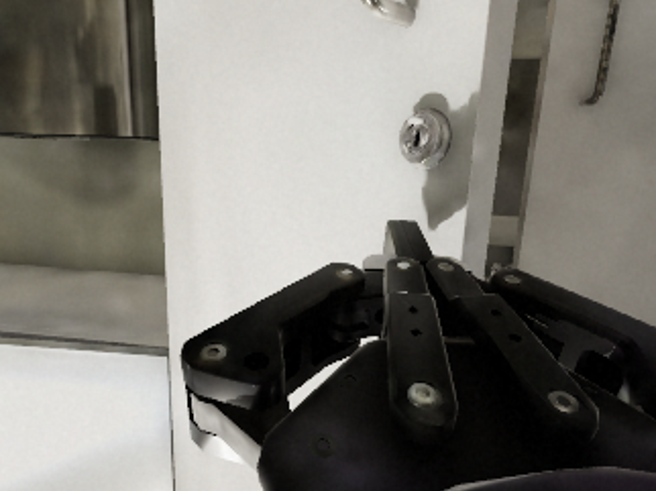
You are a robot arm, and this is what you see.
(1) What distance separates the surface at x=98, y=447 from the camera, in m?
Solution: 0.54 m.
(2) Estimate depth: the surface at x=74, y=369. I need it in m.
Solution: 0.52 m or so.
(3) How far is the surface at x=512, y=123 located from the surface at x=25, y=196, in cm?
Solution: Approximately 95 cm.
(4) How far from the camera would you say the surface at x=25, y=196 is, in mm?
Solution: I'd say 843 mm.
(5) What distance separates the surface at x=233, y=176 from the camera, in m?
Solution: Its depth is about 0.32 m.
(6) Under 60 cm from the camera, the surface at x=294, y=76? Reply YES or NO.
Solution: YES
